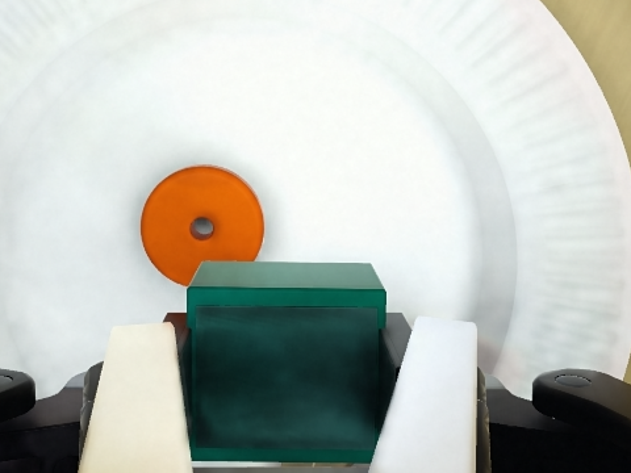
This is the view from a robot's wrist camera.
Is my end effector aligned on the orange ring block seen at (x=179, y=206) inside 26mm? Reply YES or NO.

NO.

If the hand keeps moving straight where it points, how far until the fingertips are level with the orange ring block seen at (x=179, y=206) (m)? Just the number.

0.053

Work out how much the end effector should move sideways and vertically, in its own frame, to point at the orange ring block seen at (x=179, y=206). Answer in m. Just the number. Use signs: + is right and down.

-0.031, -0.026

